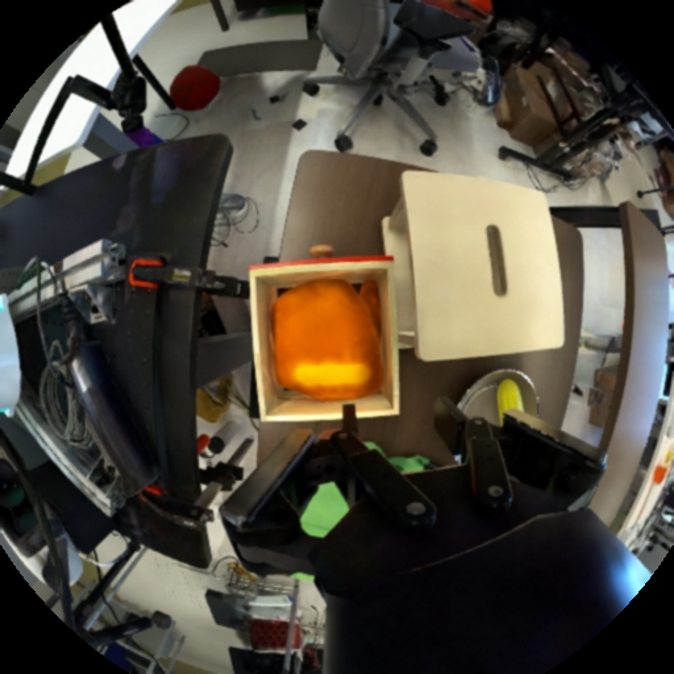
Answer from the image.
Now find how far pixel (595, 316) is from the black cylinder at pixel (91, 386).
1866 mm
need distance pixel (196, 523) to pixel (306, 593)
1582 mm
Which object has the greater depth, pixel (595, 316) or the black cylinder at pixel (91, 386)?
pixel (595, 316)
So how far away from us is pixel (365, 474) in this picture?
82 mm
